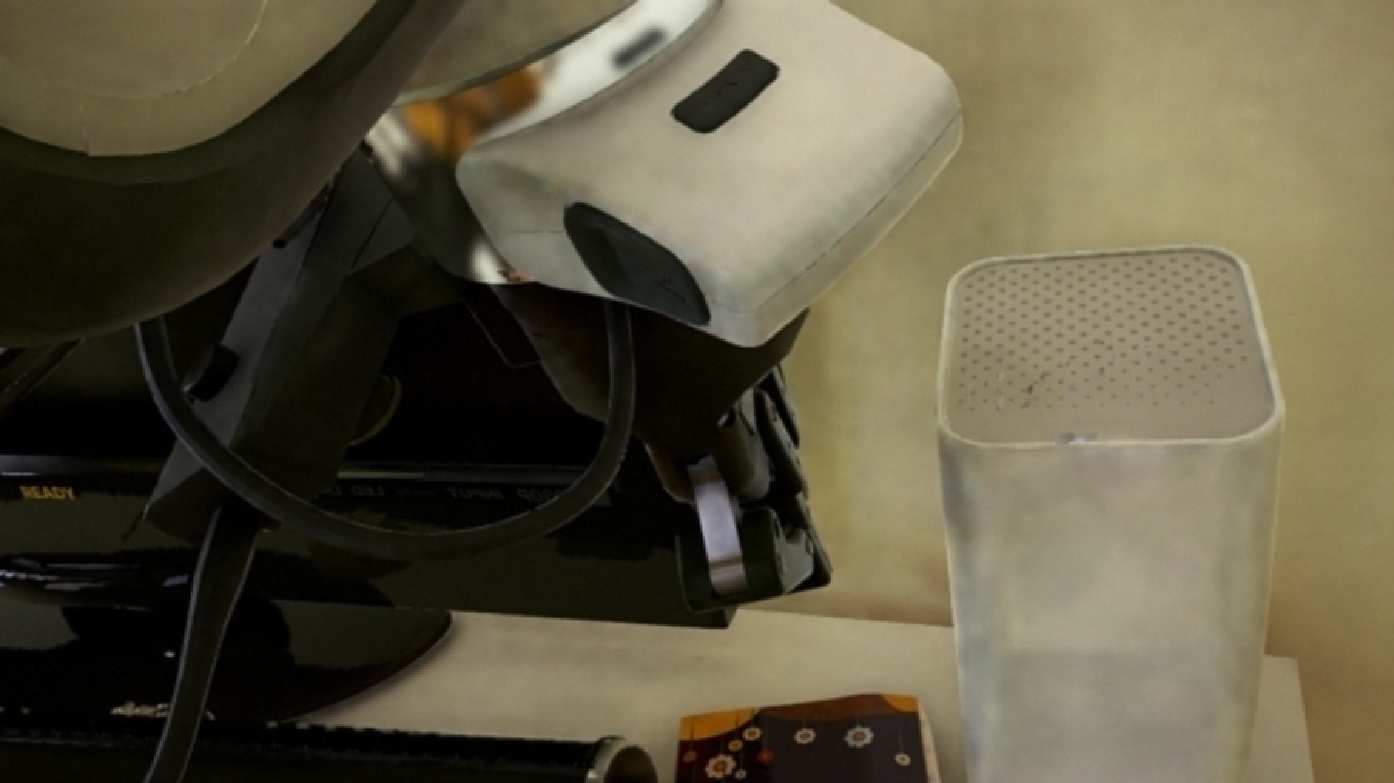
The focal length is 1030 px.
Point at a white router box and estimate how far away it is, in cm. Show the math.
Position in the image: (1104, 478)
Opposite edges: (946, 556), (1273, 556)
Apparent size = 1273 - 946 = 327 px
True size ≈ 9.9 cm
Depth = focal length × true size / apparent size = 1030 × 9.9 / 327 = 31.2 cm
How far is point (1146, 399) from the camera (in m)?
0.32
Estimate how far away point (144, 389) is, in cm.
52.1
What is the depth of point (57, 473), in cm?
55.9
